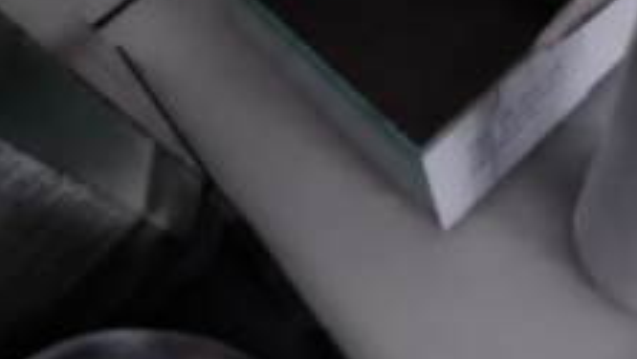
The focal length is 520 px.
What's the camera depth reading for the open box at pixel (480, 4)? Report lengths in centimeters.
41.1 centimetres
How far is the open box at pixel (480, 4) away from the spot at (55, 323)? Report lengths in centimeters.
37.4 centimetres
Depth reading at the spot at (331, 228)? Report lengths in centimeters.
38.3 centimetres
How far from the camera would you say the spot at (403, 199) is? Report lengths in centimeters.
37.4 centimetres
